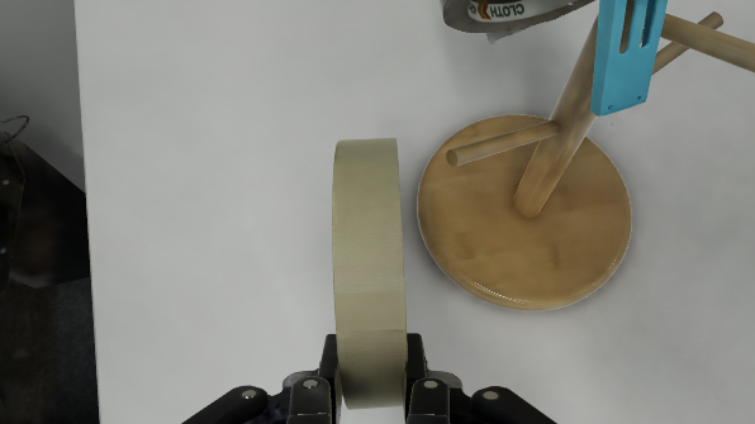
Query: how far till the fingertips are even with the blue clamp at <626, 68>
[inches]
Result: It's 0.4 in.
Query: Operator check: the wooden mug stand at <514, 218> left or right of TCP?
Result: From what I can see, right.
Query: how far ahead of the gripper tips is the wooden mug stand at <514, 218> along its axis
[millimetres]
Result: 205 mm in the pointing direction.
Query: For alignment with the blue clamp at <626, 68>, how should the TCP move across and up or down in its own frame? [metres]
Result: It's 0.092 m right and 0.111 m up.
